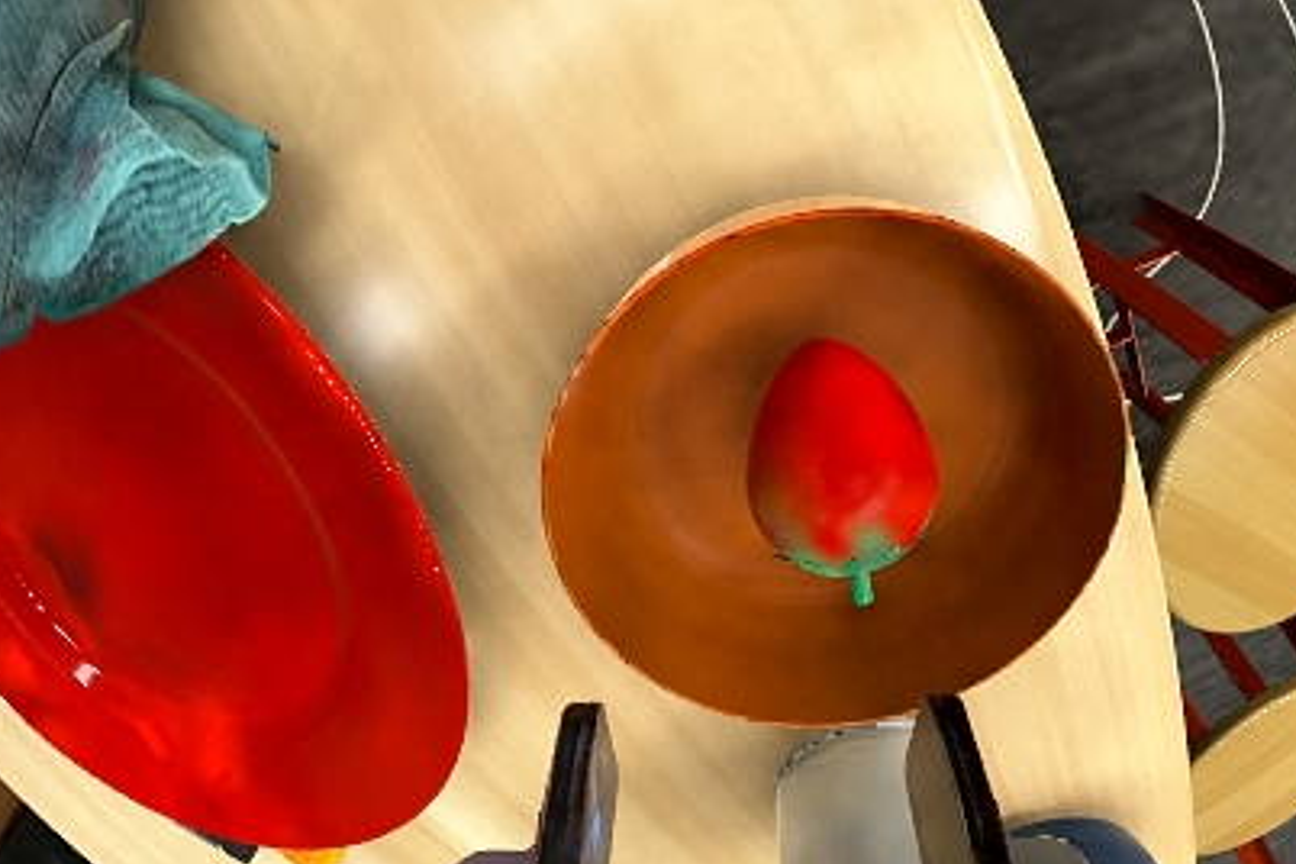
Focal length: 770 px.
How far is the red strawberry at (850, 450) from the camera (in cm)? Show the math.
Real size ≈ 4.2 cm
Edge pixels: (787, 560), (892, 378)
Size in pixels = √((892 − 787)² + (560 − 378)²) = 210 px
Depth = focal length × real size / size in pixels = 770 × 4.2 / 210 = 15.4 cm
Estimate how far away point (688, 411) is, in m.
0.183
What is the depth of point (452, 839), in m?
0.272
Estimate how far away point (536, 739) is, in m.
0.241
